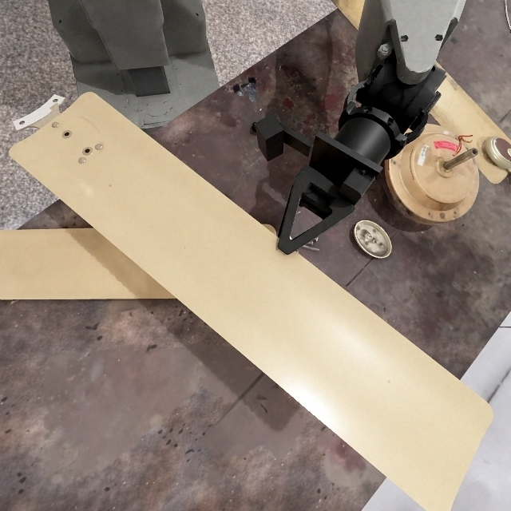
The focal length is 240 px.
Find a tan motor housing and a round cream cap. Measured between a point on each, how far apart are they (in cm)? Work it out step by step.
Tan motor housing: pixel (437, 169), depth ≈ 42.8 cm
Round cream cap: pixel (375, 237), depth ≈ 47.0 cm
Difference across the image ≈ 15.0 cm
Depth difference = 47.0 − 42.8 = 4.2 cm
Total distance = √(difference across the image² + depth difference²) = √(15.0² + 4.2²) = 15.6 cm
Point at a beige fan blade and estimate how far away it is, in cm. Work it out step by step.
Pixel: (112, 189)
Edges: (43, 104), (469, 466)
Size in the image = √((469 − 43)² + (466 − 104)²) = 559 px
Actual size ≈ 60.4 cm
Depth = focal length × actual size / size in the image = 240 × 60.4 / 559 = 25.9 cm
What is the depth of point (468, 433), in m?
0.204
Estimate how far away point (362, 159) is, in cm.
20.6
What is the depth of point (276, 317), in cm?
23.4
